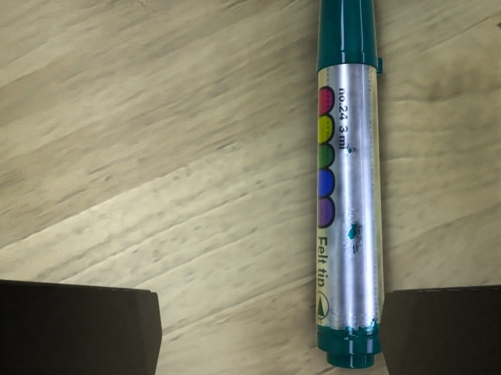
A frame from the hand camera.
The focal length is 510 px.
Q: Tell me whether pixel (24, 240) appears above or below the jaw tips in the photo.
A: above
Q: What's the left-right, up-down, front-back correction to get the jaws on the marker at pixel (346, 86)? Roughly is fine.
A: right: 2 cm; up: 2 cm; forward: 7 cm
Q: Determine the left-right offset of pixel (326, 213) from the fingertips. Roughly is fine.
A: right: 2 cm
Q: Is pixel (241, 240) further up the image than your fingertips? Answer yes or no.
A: yes
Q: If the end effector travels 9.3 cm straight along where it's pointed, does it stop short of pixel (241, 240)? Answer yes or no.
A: no
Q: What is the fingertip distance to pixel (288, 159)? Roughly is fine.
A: 7 cm
